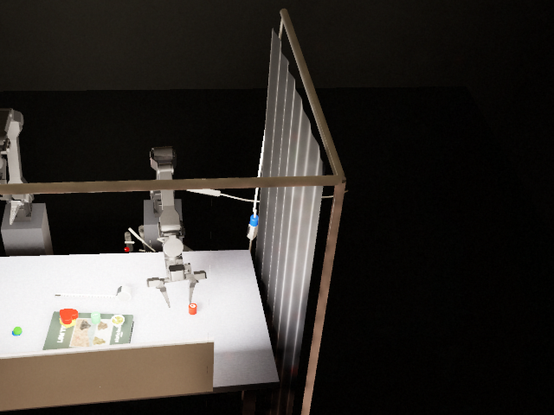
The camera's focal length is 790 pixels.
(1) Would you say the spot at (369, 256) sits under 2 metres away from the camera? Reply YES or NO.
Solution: NO
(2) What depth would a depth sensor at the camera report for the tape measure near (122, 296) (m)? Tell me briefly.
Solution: It's roughly 2.55 metres from the lens.
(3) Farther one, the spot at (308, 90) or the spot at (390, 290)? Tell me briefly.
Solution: The spot at (390, 290) lies farther out.
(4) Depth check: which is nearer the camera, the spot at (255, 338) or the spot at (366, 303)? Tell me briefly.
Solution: The spot at (255, 338) is the nearer one.
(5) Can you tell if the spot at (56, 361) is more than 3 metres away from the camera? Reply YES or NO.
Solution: NO
